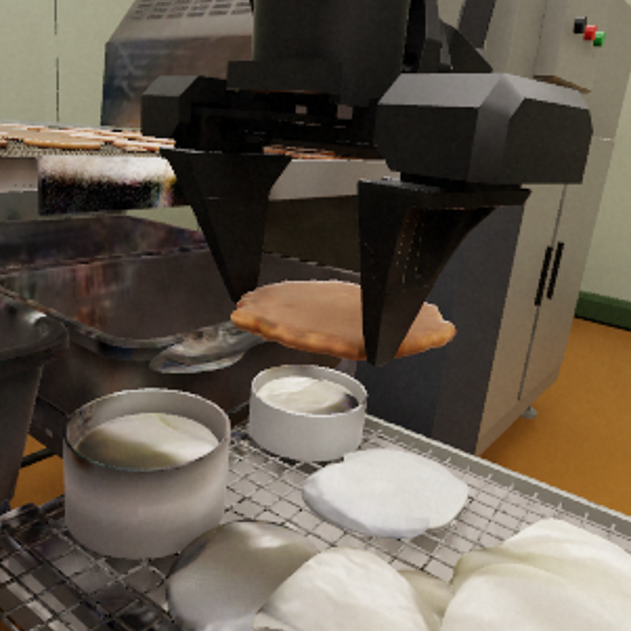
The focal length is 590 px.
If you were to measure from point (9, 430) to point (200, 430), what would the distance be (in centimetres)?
19.1

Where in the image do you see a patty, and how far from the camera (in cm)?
(336,313), 25.5 cm

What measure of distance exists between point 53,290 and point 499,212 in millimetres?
672

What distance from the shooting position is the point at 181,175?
10.12 inches

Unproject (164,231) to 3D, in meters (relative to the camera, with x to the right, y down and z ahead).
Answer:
(-0.358, -0.201, 1.367)

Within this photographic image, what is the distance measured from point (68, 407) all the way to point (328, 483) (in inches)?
16.32

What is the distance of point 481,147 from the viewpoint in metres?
0.149

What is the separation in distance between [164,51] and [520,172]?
1136 millimetres

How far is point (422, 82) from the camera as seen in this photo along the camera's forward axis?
16.4 centimetres

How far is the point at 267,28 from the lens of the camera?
20.0 cm

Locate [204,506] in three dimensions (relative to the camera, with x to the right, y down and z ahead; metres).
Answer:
(-0.091, 0.154, 0.480)

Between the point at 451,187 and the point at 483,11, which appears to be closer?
the point at 451,187

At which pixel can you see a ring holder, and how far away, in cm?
(137, 518), 45.0 cm

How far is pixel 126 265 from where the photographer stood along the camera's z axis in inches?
39.72

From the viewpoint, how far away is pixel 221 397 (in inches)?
32.88

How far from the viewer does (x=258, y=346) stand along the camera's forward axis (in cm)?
84.3

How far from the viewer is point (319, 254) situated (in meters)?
1.568
